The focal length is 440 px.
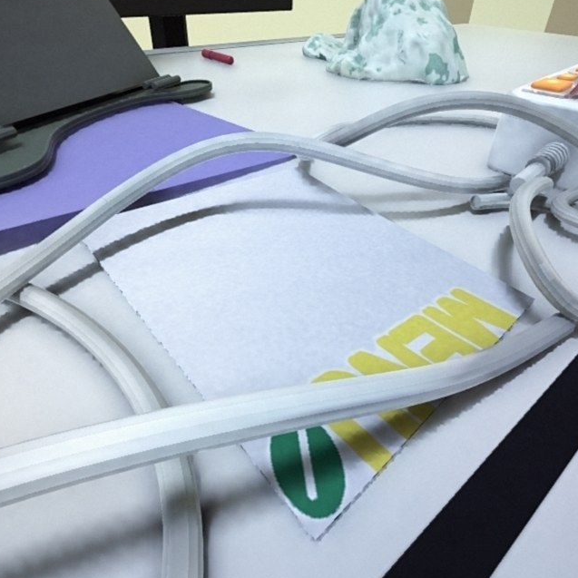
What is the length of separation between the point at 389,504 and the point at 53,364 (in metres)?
0.10

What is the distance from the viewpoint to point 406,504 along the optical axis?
0.320 ft

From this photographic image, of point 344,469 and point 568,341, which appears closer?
point 344,469

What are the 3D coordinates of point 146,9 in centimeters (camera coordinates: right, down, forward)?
(-21.2, -41.6, 65.6)

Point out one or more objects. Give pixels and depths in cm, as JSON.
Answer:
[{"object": "cloth", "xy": [393, 14], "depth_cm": 44.6}, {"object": "light grey cable", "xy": [422, 113], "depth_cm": 18.9}]

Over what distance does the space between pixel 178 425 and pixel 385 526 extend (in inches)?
2.20

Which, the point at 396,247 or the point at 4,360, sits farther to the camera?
the point at 396,247

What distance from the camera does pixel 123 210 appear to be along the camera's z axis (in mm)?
209

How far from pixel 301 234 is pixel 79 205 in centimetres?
10.0

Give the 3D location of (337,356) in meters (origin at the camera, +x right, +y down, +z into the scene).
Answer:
(0.015, 0.020, 0.131)

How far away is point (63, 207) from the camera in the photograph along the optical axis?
19.6 centimetres

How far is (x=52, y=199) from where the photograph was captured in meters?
0.21

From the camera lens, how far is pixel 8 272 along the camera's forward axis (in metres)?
0.14

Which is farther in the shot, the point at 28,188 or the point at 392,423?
the point at 28,188

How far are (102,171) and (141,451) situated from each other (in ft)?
0.70

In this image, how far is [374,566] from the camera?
0.287ft

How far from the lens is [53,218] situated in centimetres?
20.2

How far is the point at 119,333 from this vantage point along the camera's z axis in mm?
141
